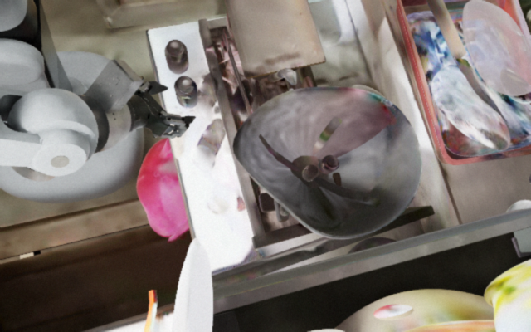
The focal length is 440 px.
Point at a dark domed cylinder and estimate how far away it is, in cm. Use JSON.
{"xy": [188, 95], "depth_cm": 92.7}
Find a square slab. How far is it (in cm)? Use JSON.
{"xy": [261, 39], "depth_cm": 85.1}
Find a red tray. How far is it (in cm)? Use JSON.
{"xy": [444, 152], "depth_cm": 79.5}
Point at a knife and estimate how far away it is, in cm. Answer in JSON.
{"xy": [440, 7], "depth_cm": 85.5}
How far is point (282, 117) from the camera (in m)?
0.795
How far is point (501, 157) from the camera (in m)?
0.806
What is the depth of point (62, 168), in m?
0.492
